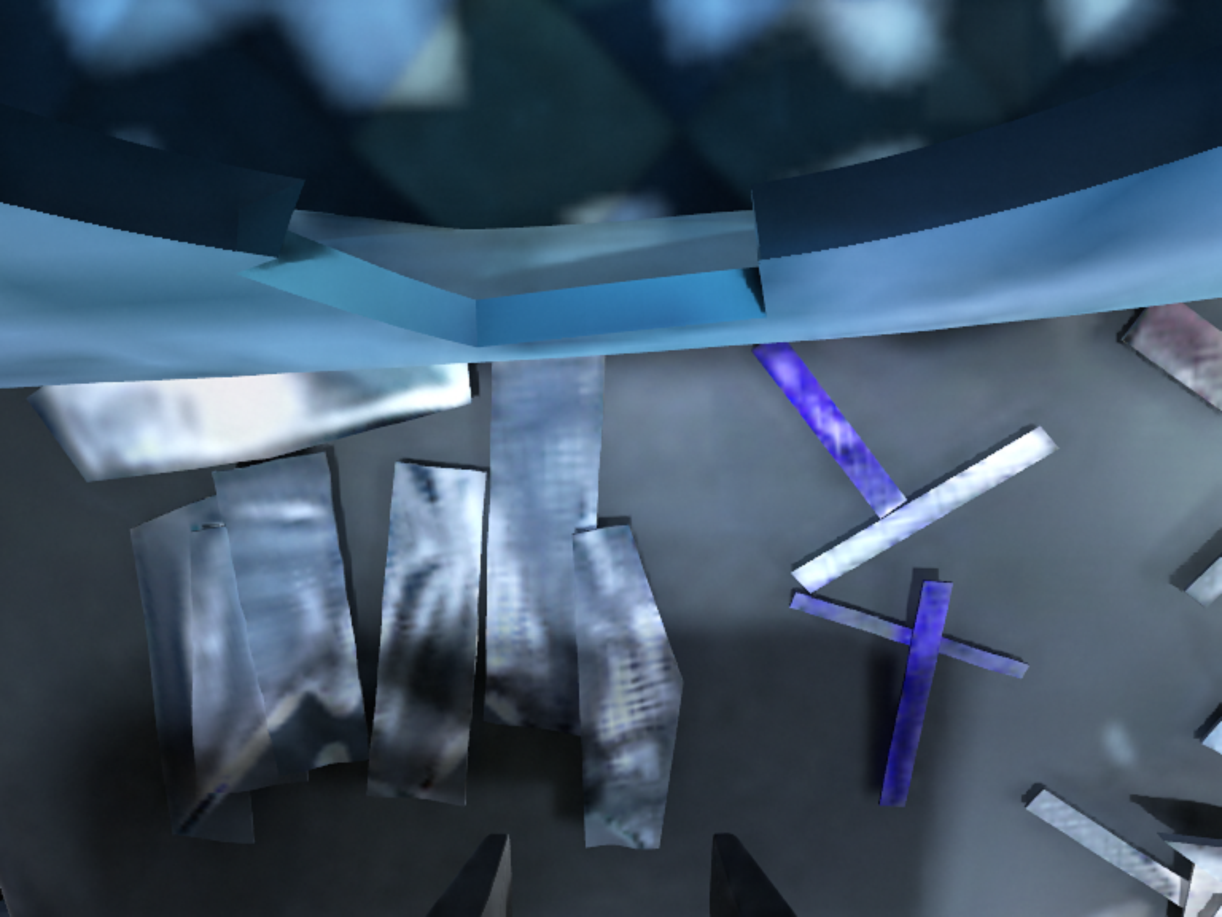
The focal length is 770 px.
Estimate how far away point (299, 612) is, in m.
0.115
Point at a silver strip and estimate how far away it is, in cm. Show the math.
Pixel: (637, 728)
Opposite edges: (579, 688), (682, 684)
Apparent span = √((682 - 579)² + (688 - 684)²) = 103 px
Actual span ≈ 1.6 cm
Distance from the camera = focal length · actual span / apparent span = 770 · 1.6 / 103 = 12.0 cm
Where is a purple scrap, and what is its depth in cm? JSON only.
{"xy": [826, 417], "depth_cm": 10.7}
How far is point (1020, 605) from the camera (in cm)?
11.8
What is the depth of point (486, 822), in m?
0.132
